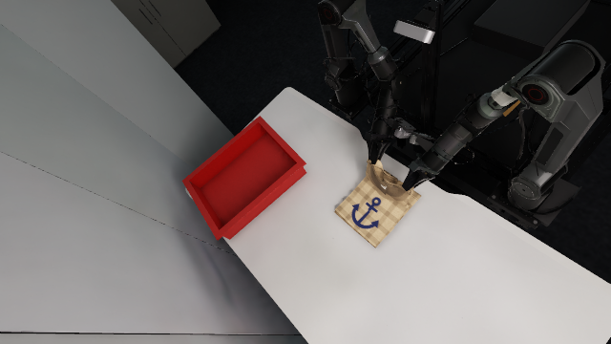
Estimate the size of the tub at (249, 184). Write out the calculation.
True size ~ 37.9 cm
Edges: (201, 214), (285, 141)
Size in pixels = sqrt((285 - 201)**2 + (214 - 141)**2) = 111 px
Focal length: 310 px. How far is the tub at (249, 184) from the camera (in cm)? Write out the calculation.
Depth = focal length * true size / size in pixels = 310 * 37.9 / 111 = 105.8 cm
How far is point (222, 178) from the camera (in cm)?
118.7
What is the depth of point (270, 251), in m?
0.996
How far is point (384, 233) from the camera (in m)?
0.891
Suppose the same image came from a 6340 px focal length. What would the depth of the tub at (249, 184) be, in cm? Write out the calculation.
Depth = focal length * true size / size in pixels = 6340 * 37.9 / 111 = 2164.7 cm
